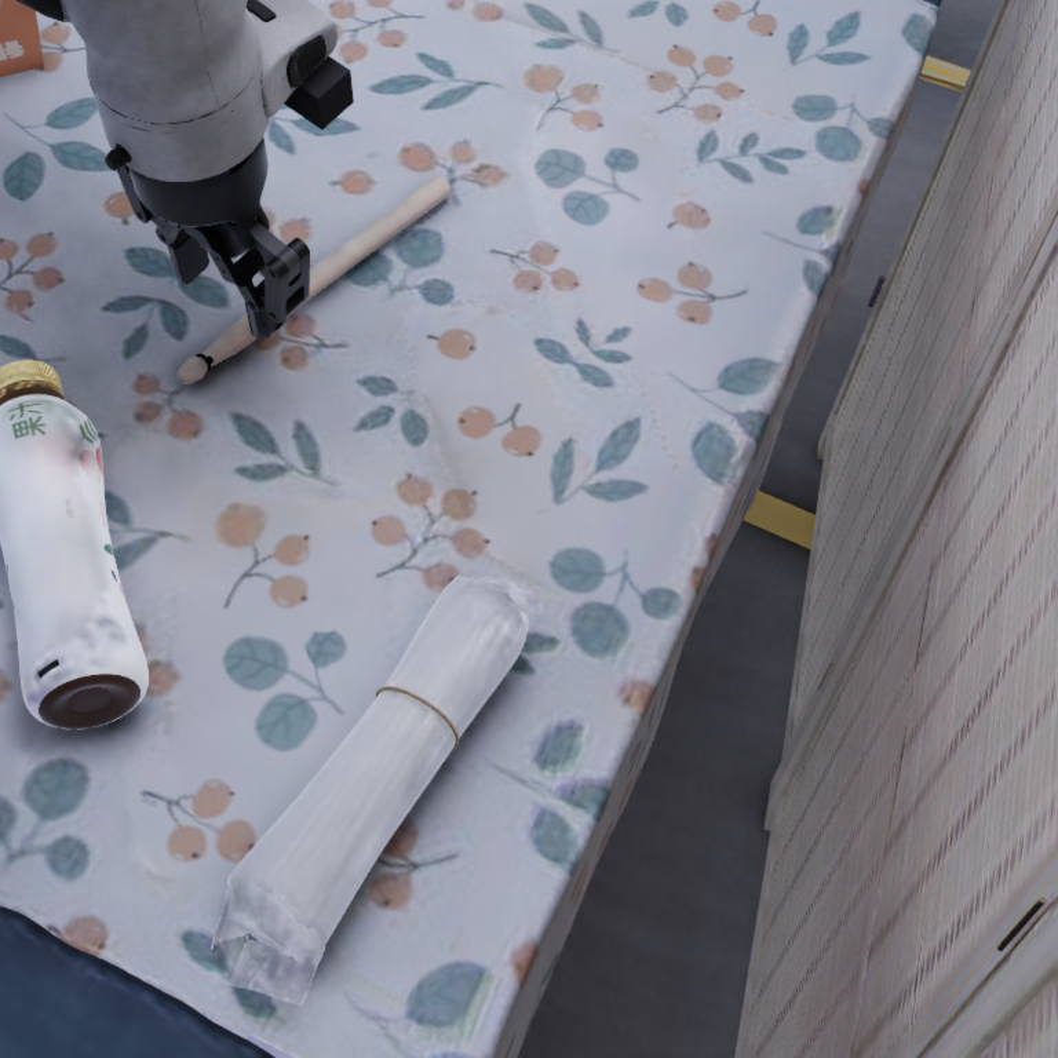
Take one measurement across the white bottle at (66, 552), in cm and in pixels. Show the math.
Physical span ≈ 5.7 cm
Opposite edges: (5, 565), (111, 543)
Span in pixels = √((111 − 5)² + (565 − 543)²) = 108 px
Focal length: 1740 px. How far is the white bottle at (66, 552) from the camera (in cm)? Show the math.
Distance = focal length × physical span / span in pixels = 1740 × 5.7 / 108 = 91.8 cm
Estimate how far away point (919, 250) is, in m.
1.627
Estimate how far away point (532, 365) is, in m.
1.077
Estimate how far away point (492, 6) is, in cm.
128.0
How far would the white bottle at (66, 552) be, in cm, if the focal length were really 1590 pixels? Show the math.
Distance = focal length × physical span / span in pixels = 1590 × 5.7 / 108 = 83.9 cm
